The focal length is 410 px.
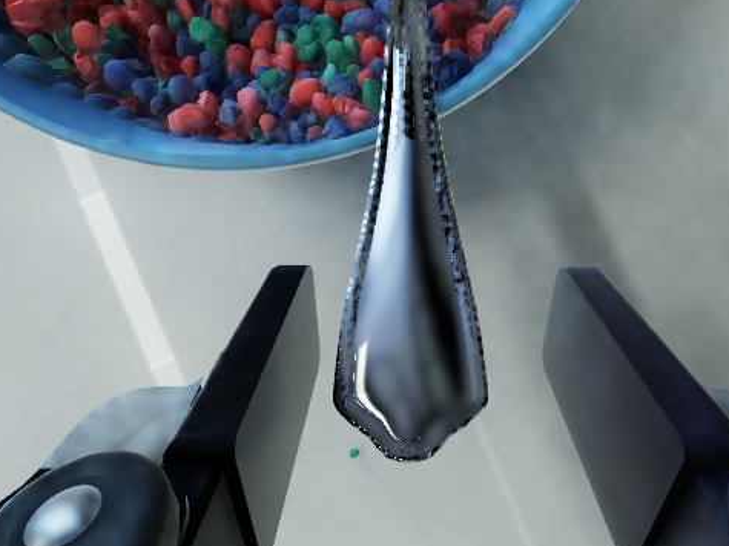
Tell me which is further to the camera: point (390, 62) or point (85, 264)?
point (85, 264)

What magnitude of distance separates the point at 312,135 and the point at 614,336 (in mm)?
84

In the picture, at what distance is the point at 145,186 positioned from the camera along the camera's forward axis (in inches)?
6.17

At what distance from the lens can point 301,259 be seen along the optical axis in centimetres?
14.9

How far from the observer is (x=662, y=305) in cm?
13.2

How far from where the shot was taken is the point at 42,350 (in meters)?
0.160

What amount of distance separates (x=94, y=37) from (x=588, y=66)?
0.479 ft

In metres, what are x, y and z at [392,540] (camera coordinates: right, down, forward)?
(0.010, 0.092, 0.142)

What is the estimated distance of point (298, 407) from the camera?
6.4 cm

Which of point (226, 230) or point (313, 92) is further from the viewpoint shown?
point (226, 230)

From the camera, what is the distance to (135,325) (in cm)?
15.6

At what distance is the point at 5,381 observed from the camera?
0.531 ft

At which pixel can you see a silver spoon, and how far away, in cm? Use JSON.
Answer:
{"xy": [387, 367], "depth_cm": 6.0}

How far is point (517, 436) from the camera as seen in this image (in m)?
0.137

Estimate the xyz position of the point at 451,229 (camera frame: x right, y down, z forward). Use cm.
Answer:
(1.5, -0.7, 6.6)

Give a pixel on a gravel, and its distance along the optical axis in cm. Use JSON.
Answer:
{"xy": [94, 52], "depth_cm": 10.9}

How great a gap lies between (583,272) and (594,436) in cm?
2.4

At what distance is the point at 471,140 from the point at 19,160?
16.2 centimetres

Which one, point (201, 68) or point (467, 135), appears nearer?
point (201, 68)
